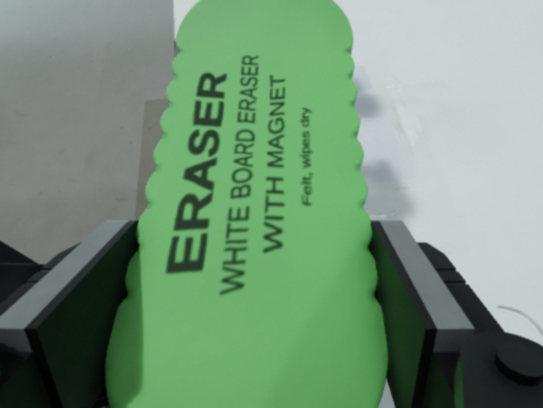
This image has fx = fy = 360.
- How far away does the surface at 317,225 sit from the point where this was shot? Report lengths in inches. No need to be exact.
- Approximately 3 in.
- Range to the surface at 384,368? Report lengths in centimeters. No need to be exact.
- Depth: 6 cm.
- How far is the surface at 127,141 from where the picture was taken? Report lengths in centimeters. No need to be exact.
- Somewhere near 140 cm.
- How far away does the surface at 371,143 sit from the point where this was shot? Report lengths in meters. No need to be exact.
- The camera is 0.38 m from the surface at 371,143.
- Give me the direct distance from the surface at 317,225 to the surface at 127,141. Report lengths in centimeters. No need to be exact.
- 145 cm
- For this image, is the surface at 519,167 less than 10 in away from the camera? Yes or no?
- no
